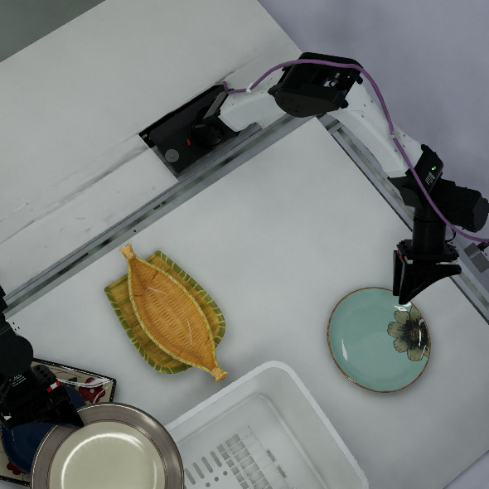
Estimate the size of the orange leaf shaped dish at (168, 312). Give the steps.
True span ≈ 29.6 cm
Edges: (120, 249), (219, 381)
Span in the image = √((219 - 120)² + (381 - 249)²) = 165 px
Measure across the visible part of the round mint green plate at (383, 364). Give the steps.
True span ≈ 19.9 cm
Edges: (331, 312), (425, 367)
Span in the image = √((425 - 331)² + (367 - 312)²) = 109 px
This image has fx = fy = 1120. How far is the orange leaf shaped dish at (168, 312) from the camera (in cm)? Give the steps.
Distance from the camera = focal length · true span / span in the image = 1120 · 29.6 / 165 = 200.9 cm
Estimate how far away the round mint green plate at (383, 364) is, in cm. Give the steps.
Distance from the camera = focal length · true span / span in the image = 1120 · 19.9 / 109 = 204.5 cm
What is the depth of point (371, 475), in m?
2.003
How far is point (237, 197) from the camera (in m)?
2.176
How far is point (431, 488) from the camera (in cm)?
200.7
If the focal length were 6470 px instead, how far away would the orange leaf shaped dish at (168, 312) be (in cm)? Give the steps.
Distance from the camera = focal length · true span / span in the image = 6470 · 29.6 / 165 = 1160.7 cm
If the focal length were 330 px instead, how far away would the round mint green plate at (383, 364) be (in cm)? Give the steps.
Distance from the camera = focal length · true span / span in the image = 330 · 19.9 / 109 = 60.2 cm
